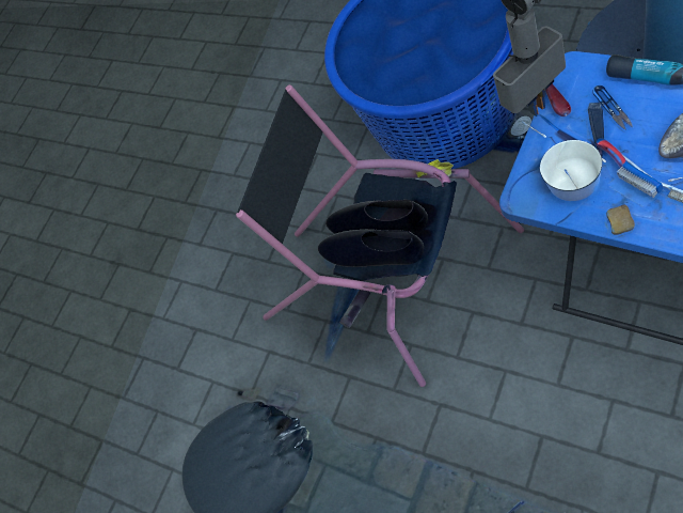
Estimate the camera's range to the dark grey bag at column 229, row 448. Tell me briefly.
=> Somewhere near 6.4ft.
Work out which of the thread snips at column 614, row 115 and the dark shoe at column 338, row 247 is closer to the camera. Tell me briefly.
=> It's the thread snips.
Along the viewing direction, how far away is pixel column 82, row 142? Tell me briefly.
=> I'd say 9.2ft.
